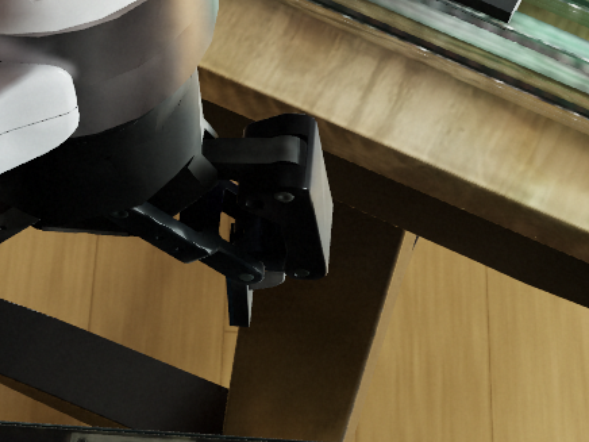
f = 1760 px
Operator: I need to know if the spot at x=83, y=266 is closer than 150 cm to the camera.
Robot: no
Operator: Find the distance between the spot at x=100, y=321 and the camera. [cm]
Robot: 181 cm
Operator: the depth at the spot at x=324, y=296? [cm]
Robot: 127 cm
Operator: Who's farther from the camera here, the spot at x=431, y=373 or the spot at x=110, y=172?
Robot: the spot at x=431, y=373
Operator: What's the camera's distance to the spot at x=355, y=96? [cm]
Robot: 107 cm
